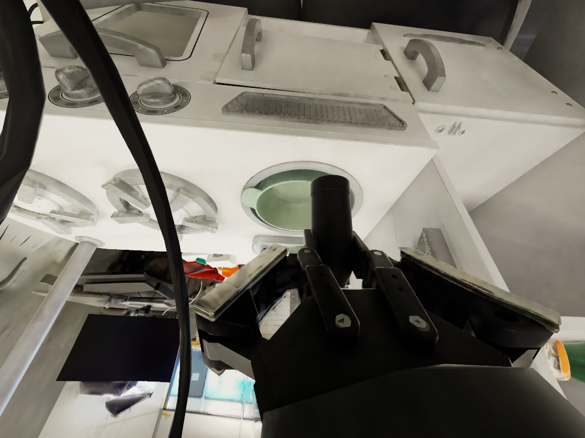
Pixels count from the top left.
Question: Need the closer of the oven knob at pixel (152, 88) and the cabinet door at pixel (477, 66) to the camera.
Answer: the oven knob

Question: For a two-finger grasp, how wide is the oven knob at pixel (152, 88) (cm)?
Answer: 3.3 centimetres

